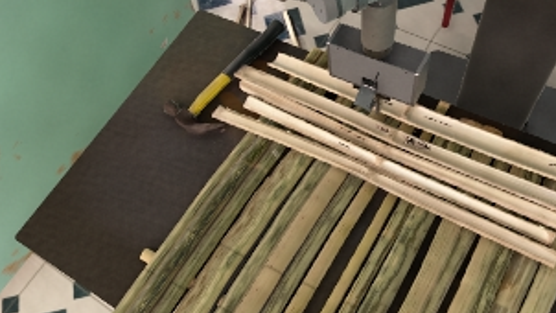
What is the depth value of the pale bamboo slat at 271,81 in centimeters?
106.9 centimeters

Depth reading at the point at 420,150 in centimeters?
95.6 centimeters

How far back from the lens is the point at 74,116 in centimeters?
147.3 centimeters

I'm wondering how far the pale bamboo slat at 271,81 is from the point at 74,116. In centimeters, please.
67.9 centimeters

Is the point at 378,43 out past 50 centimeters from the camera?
Yes

